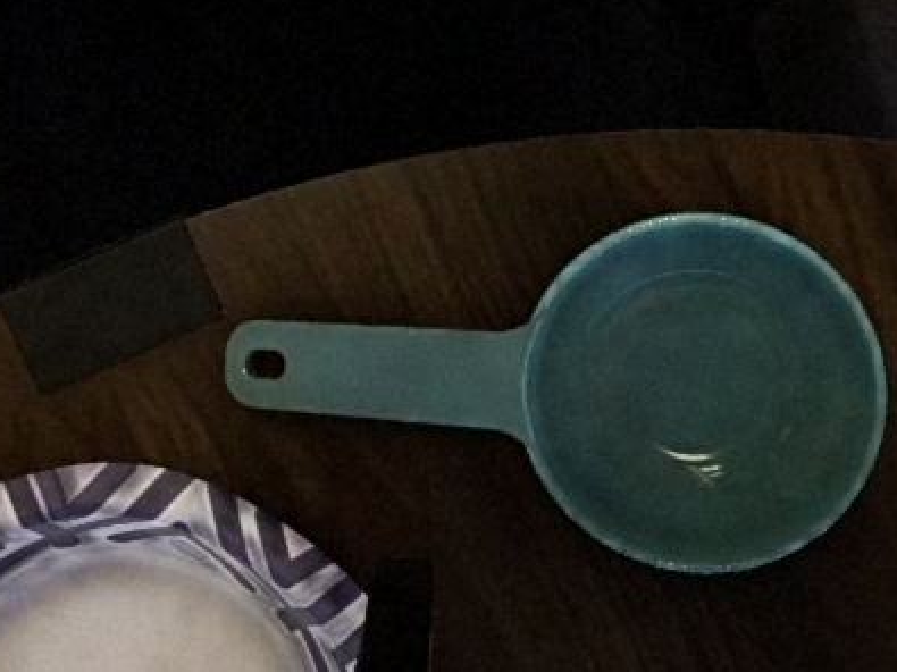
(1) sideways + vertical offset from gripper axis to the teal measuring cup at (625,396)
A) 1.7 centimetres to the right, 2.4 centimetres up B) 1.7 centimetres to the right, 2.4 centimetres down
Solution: B) 1.7 centimetres to the right, 2.4 centimetres down
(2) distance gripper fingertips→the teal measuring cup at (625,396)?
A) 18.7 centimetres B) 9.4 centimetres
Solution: A) 18.7 centimetres
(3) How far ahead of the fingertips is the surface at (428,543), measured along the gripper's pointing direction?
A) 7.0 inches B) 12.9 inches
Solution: A) 7.0 inches
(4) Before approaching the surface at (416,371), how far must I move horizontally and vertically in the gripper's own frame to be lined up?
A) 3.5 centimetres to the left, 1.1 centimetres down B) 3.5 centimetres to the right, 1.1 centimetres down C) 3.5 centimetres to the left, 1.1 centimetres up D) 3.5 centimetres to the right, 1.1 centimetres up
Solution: A) 3.5 centimetres to the left, 1.1 centimetres down
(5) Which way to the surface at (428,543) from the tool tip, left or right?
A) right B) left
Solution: B) left
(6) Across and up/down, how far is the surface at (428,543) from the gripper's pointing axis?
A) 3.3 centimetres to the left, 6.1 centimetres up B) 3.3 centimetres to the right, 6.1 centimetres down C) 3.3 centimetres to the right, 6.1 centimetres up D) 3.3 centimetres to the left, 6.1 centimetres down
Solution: D) 3.3 centimetres to the left, 6.1 centimetres down
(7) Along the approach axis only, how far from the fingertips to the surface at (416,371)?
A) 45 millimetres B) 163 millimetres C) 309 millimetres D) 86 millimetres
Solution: B) 163 millimetres
